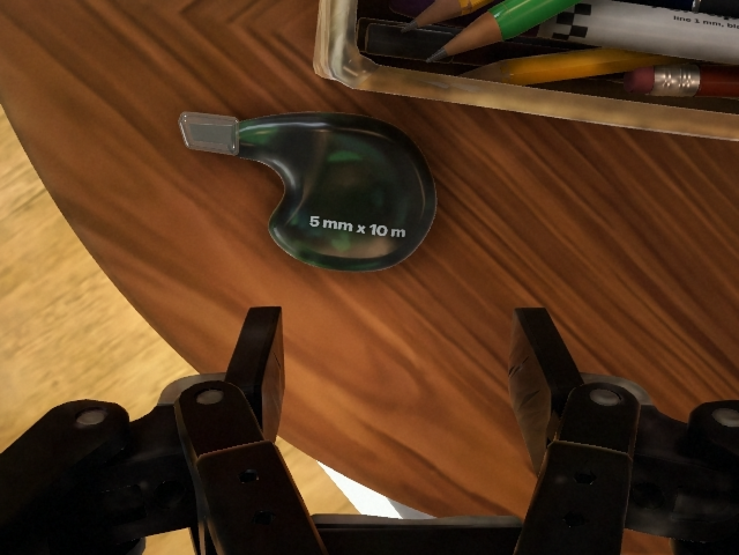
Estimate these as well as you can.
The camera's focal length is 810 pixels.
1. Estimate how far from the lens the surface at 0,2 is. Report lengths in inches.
9.7
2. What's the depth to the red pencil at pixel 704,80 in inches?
8.4
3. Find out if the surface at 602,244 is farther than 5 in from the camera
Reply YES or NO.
YES.
